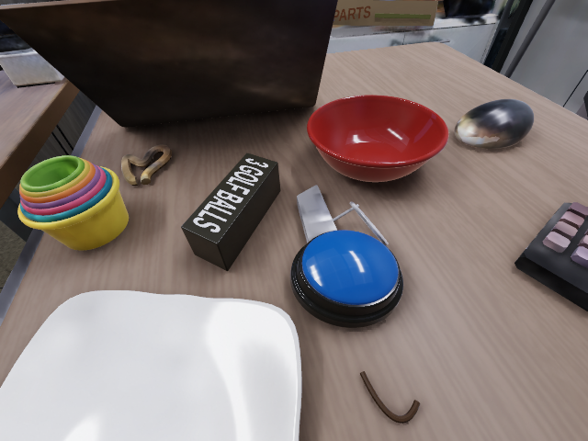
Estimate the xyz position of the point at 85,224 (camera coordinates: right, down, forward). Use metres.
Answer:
(-0.192, 0.004, 0.265)

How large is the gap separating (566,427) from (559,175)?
0.933 feet

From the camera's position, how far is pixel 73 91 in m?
0.487

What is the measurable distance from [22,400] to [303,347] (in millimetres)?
190

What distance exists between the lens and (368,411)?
0.617 feet

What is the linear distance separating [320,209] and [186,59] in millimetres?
241

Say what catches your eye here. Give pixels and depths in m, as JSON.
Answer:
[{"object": "nested cups", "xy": [79, 200], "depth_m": 0.254}, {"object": "blue button", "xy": [327, 277], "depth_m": 0.216}, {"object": "red bowl", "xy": [363, 152], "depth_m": 0.381}, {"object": "shiny dark ellipsoid", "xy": [511, 123], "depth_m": 0.362}]

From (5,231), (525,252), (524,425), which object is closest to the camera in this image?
(524,425)

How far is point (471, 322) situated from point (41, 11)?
457 millimetres

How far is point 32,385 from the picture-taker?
195mm

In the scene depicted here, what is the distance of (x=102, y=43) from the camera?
11.87 inches

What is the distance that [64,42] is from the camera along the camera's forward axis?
29.4cm

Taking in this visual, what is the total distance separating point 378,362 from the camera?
0.208m

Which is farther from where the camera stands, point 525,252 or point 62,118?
point 62,118

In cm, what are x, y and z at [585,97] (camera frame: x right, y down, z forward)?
(81.6, -34.3, 80.1)

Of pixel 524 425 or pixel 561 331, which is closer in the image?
pixel 524 425

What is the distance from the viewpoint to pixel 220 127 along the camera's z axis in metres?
0.452

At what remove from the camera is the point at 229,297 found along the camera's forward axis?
249 millimetres
